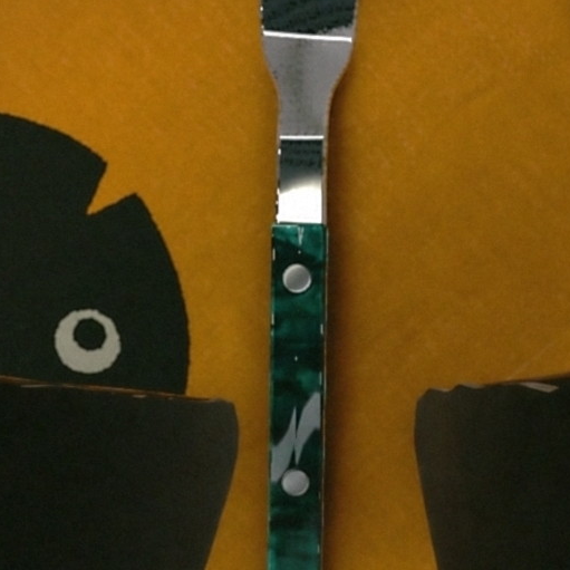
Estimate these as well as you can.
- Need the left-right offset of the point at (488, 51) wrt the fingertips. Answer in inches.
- 1.6 inches to the right
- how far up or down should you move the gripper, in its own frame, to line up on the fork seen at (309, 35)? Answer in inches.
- 2.3 inches up
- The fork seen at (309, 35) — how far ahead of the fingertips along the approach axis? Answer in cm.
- About 6.6 centimetres
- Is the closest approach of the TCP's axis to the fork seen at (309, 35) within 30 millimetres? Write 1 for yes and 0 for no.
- 0
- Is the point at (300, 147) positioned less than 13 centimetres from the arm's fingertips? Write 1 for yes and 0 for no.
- 1
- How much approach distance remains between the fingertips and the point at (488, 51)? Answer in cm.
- About 6.6 centimetres
